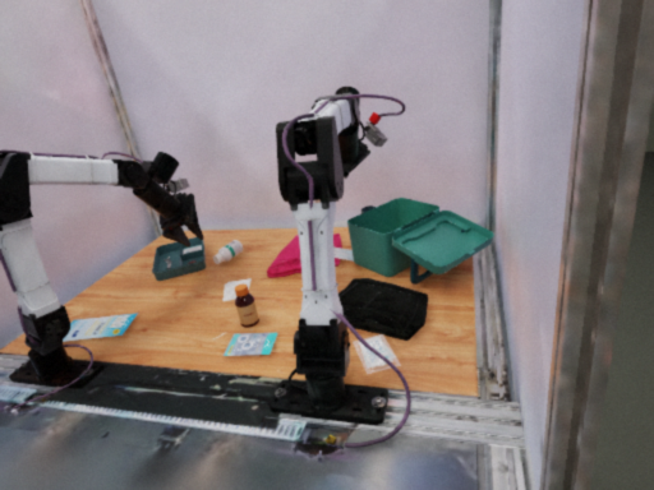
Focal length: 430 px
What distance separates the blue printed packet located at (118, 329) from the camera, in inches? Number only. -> 41.2
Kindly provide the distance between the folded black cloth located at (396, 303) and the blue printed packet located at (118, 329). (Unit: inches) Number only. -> 26.3
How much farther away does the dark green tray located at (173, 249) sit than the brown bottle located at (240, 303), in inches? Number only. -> 19.5
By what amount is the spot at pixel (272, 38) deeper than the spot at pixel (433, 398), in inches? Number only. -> 21.6
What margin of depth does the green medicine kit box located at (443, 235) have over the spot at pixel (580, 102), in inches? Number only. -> 33.0
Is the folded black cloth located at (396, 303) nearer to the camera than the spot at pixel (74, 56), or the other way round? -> folded black cloth located at (396, 303)
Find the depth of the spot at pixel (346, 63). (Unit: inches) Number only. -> 49.0
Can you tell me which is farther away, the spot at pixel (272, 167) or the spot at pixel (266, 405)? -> spot at pixel (272, 167)
